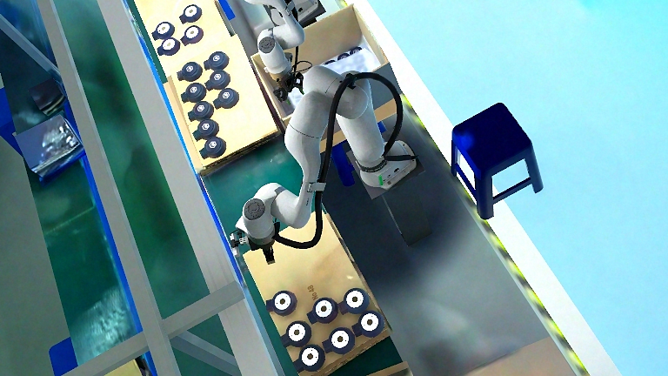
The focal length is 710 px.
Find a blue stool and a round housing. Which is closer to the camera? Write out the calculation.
Blue stool: pixel (503, 147), depth: about 305.2 cm
Round housing: pixel (290, 335), depth: about 250.0 cm
Comparison: 250.0 < 305.2
Closer to the camera: round housing
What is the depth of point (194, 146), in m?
3.04
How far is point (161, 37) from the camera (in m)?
3.38
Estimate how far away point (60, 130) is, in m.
3.16
